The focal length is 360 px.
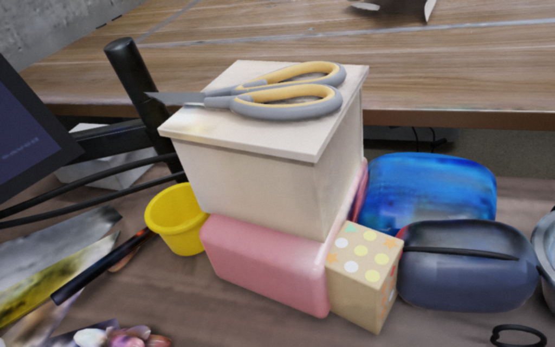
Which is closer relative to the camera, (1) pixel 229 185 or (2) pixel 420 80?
(1) pixel 229 185

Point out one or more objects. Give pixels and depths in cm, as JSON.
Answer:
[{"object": "black pen", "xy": [95, 271], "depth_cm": 39.8}, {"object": "pink container", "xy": [277, 276], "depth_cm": 32.5}, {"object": "scissors", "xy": [250, 93], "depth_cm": 30.2}, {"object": "beige dotted box", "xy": [359, 291], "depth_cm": 29.4}, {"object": "slate glasses case", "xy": [486, 257], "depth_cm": 28.2}]

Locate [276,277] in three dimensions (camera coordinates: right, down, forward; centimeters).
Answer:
(-0.1, 9.4, 32.6)

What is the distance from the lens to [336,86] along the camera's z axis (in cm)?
30.6

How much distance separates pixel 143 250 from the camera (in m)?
0.450

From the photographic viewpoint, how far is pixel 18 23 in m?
0.820

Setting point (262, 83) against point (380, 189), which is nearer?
point (262, 83)

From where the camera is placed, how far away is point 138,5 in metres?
1.157

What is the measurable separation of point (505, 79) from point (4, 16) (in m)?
0.975

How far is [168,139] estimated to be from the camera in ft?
1.592

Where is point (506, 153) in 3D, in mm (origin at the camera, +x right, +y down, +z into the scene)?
(1023, -88, 1611)

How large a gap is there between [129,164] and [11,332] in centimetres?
21.7

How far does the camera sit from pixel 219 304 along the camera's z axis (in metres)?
0.374

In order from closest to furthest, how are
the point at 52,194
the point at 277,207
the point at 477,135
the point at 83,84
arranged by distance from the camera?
the point at 277,207 → the point at 52,194 → the point at 83,84 → the point at 477,135

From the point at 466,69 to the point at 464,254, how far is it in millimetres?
308

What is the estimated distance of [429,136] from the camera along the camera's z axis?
1645mm

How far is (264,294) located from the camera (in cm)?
36.2

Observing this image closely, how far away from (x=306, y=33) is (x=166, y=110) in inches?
14.02
